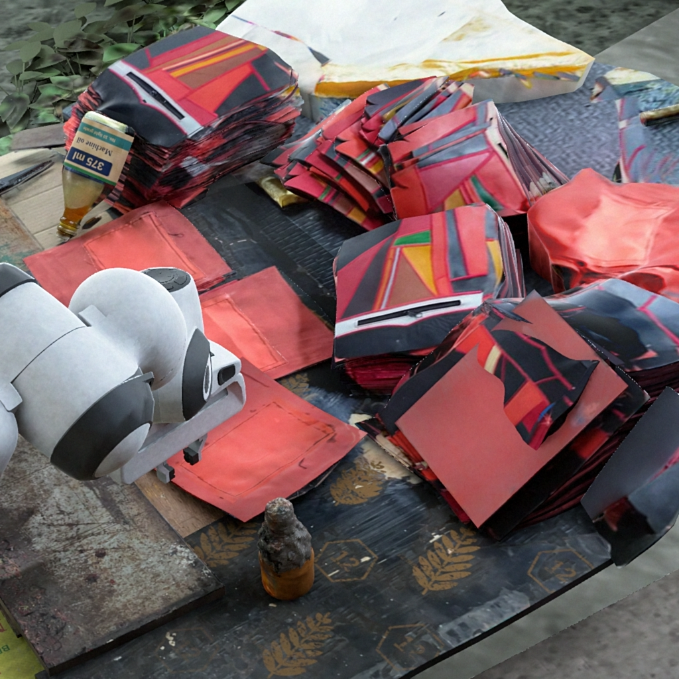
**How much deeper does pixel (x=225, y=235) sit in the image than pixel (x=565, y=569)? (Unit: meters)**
by 0.53 m

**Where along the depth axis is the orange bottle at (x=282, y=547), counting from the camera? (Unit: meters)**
Depth: 2.00 m.

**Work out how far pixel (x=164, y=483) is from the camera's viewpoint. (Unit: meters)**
Roughly 2.22 m.

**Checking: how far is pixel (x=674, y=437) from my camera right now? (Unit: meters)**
Around 2.11 m.

